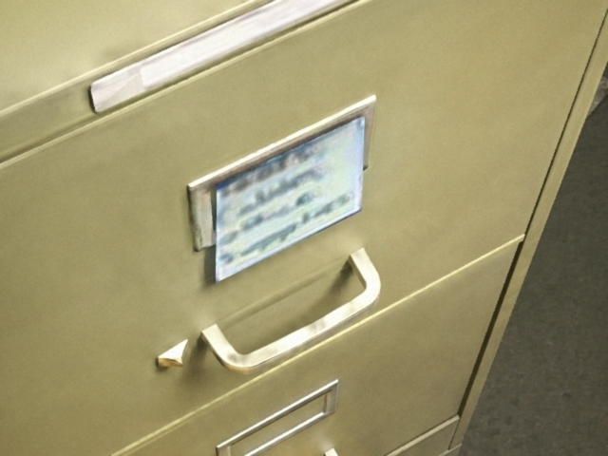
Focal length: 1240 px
The z-distance from the camera to the paper note at pixel (305,201) is 552 mm.
Measured from the camera, the closer of point (468,408) and point (364,400) is point (364,400).
In this image, the depth of point (259,87) is roughly 466 mm.
